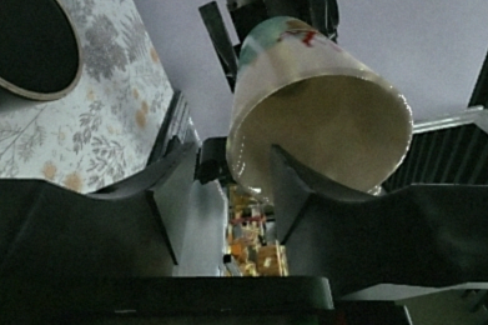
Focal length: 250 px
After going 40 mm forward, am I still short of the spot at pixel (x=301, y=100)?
Yes.
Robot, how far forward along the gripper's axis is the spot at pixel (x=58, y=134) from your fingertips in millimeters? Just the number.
108
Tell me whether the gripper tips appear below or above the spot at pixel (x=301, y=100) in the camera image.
Below.
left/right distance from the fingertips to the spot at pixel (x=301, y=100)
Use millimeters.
64 to the right
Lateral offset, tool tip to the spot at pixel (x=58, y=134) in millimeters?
220 to the left
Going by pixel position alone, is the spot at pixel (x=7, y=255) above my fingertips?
No.
